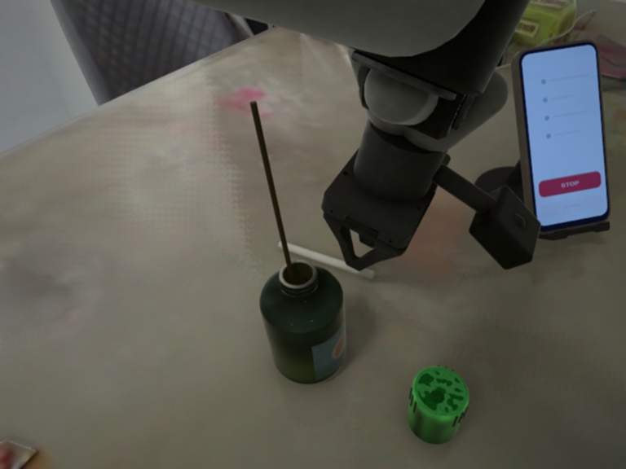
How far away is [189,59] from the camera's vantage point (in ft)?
4.077

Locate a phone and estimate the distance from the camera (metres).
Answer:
(554, 181), 0.403 metres

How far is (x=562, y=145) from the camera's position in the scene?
400 mm

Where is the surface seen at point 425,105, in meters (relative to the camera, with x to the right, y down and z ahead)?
(0.046, -0.053, 0.180)

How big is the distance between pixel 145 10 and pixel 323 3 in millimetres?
1279

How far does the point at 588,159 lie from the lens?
0.404 meters

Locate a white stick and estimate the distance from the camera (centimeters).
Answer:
(340, 265), 42.6 centimeters

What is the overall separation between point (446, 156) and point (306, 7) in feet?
0.961

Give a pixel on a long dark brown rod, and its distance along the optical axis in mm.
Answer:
(265, 159), 247 mm

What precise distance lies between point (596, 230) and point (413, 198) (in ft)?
0.705

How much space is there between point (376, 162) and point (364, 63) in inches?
4.81

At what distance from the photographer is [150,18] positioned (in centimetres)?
115.4

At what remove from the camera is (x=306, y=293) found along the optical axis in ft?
0.956

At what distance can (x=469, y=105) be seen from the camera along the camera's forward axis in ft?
0.689

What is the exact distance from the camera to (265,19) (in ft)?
0.255

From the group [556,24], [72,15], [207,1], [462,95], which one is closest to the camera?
[207,1]

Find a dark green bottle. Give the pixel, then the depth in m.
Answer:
(318, 303), 0.296 m

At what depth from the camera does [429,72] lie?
15.2cm

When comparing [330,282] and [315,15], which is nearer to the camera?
[315,15]

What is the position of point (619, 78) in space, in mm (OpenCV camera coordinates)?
(446, -227, 639)

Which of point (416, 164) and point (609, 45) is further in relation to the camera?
point (609, 45)

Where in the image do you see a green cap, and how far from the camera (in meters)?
(439, 417), 0.279 meters
